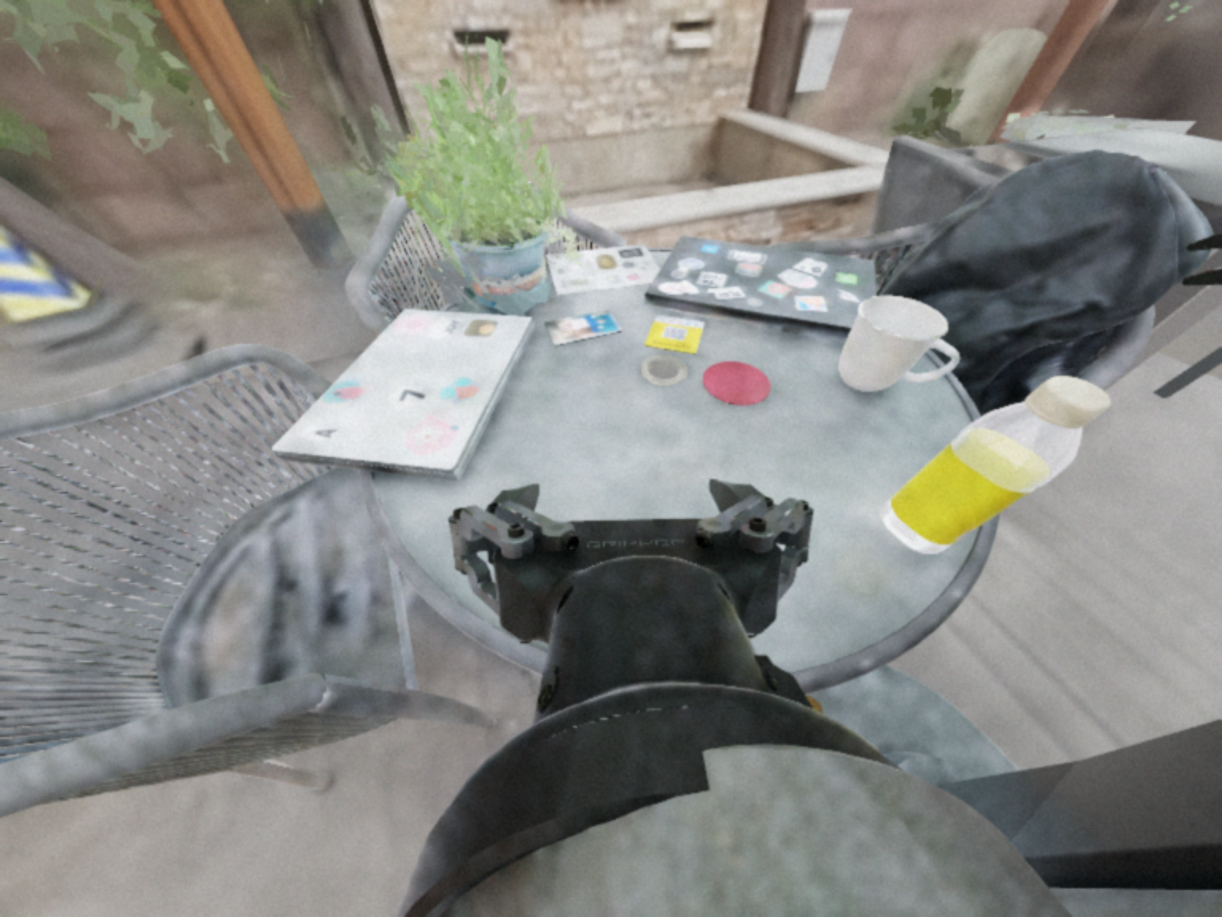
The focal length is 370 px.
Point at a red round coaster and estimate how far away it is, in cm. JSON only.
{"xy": [756, 389], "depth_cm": 51.1}
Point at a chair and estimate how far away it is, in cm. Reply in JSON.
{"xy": [307, 632], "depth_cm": 61.8}
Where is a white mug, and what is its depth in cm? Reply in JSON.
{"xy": [888, 336], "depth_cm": 42.9}
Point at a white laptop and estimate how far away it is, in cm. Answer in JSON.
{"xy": [454, 395], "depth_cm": 48.2}
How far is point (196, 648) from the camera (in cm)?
60.4
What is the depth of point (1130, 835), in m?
0.245
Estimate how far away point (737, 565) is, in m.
0.111
